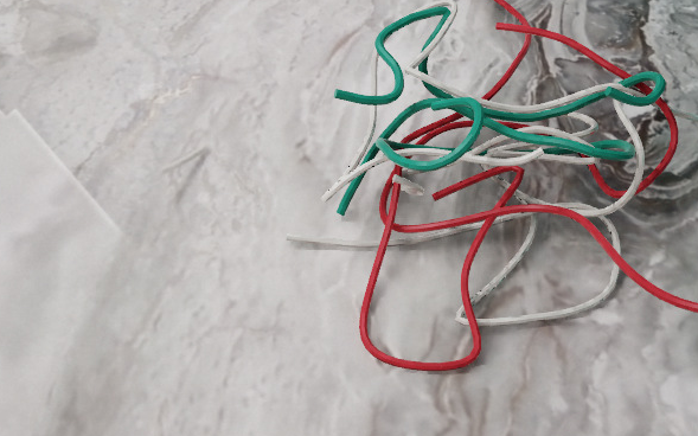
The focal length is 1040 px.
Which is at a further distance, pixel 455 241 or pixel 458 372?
pixel 455 241

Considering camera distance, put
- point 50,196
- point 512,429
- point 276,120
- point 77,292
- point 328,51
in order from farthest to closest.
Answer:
point 328,51 → point 276,120 → point 50,196 → point 77,292 → point 512,429

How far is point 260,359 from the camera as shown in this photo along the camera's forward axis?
304 mm

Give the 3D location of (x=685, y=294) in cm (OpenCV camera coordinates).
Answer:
(10.6, 2.4, 32.6)

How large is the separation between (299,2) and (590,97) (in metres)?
0.137

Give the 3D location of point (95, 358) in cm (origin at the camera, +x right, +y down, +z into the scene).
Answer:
(-7.4, 4.1, 30.2)

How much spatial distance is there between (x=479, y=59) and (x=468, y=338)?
130 mm

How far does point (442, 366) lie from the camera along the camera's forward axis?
0.301 meters

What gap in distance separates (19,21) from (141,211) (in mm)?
112

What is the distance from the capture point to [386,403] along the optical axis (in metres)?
0.295

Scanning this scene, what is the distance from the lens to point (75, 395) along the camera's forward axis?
29.3 cm

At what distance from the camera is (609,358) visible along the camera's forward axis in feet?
1.012

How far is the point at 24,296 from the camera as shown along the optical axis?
315mm

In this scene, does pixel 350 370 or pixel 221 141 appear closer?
pixel 350 370

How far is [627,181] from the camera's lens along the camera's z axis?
0.357m

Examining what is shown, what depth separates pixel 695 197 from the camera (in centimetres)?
35.4

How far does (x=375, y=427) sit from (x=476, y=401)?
0.101 ft
